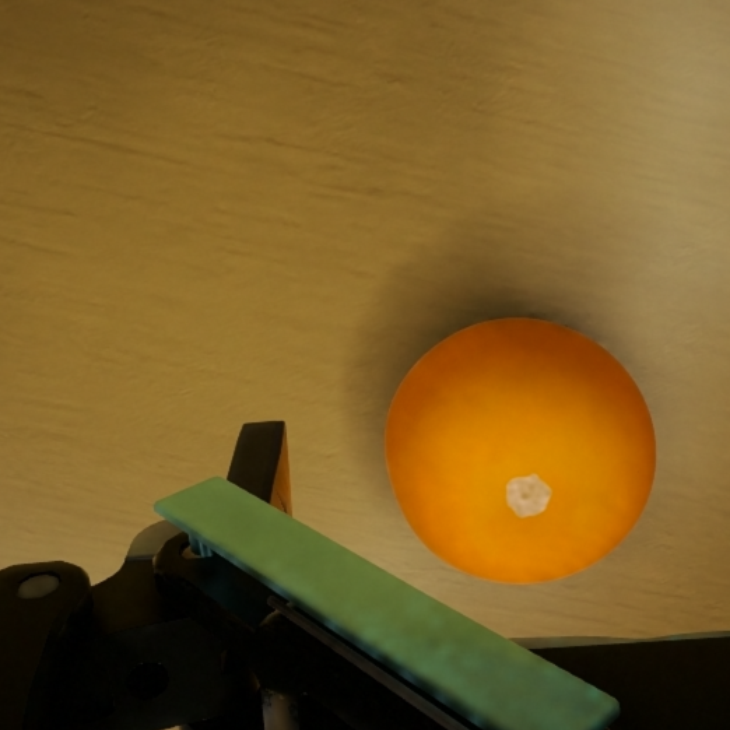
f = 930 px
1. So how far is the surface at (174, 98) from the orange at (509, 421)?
~12.8 cm.
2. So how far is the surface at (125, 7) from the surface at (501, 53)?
~10.2 cm.
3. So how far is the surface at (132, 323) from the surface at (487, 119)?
~12.1 cm.
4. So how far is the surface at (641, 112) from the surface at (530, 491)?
~11.1 cm.
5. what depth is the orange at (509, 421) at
~23.4 cm.
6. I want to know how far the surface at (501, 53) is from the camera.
~25.4 cm.
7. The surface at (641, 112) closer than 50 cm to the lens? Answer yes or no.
Yes.
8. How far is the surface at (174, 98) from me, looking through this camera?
~25.9 cm.
